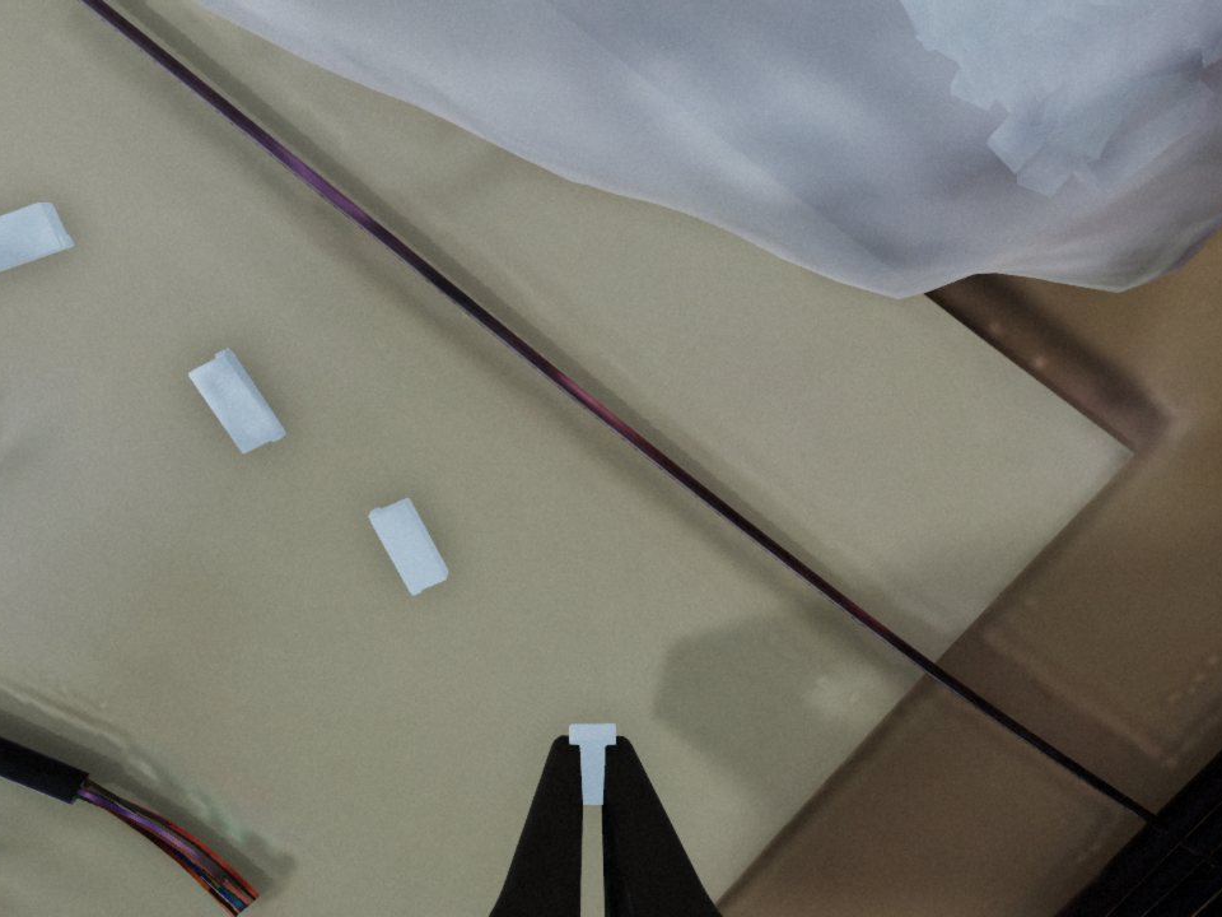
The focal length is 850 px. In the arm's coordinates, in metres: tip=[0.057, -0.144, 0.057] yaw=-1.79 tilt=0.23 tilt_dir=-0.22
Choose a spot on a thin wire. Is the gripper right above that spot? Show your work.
Thin wire: at (745, 525)
Where the gripper would land: (586, 686)
Offset right in the image ≈ 0.023 m
Offset up in the image ≈ 0.030 m
Image right, in the arm's axes = (cos(yaw), sin(yaw)) = (cos(-1.79), sin(-1.79)) = (-0.217, -0.976)
Image up, in the arm's axes = (-sin(yaw), cos(yaw)) = (0.976, -0.217)
Move = offset right × image right + offset up × image up = 0.023 × (-0.217, -0.976) + 0.030 × (0.976, -0.217) = (0.024, -0.029) m
New position = tip + move = (0.057, -0.144) + (0.024, -0.029) = (0.081, -0.173) m
Length of the move = √(0.024² + (-0.029)²) = 0.038 m
Lined up (within 0.02 m)? 0.038 ≥ 0.02, so no
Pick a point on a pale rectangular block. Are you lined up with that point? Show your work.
Pale rectangular block: at (246, 418)
Where the gripper would land: (586, 686)
Offset right in the image ≈ -0.048 m
Offset up in the image ≈ 0.047 m
Image right, in the arm's axes = (cos(yaw), sin(yaw)) = (cos(-1.79), sin(-1.79)) = (-0.217, -0.976)
Image up, in the arm's axes = (-sin(yaw), cos(yaw)) = (0.976, -0.217)
Move = offset right × image right + offset up × image up = -0.048 × (-0.217, -0.976) + 0.047 × (0.976, -0.217) = (0.056, 0.037) m
New position = tip + move = (0.057, -0.144) + (0.056, 0.037) = (0.113, -0.107) m
Length of the move = √(0.056² + 0.037²) = 0.067 m
Lined up (within 0.02 m)? 0.067 ≥ 0.02, so no
